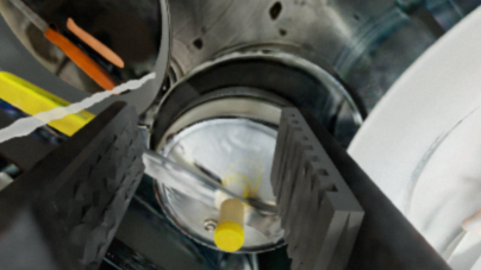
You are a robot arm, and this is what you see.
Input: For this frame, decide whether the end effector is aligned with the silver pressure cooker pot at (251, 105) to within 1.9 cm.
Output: No.
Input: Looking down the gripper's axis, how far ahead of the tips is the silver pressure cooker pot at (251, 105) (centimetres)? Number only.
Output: 13.2
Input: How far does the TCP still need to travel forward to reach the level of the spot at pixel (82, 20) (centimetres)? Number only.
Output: 23.6
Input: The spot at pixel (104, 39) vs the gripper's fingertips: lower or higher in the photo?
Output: Higher.
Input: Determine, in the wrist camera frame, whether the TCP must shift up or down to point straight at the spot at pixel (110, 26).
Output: up
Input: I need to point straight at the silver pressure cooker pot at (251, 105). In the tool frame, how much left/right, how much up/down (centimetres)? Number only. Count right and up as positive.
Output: 2.6, -3.8
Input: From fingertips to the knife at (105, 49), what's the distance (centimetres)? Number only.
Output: 26.8
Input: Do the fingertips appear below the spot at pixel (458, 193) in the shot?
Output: No.
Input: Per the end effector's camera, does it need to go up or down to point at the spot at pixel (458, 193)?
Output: down
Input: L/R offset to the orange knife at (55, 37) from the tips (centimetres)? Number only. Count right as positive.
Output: -18.7
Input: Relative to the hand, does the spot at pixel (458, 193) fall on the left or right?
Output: right
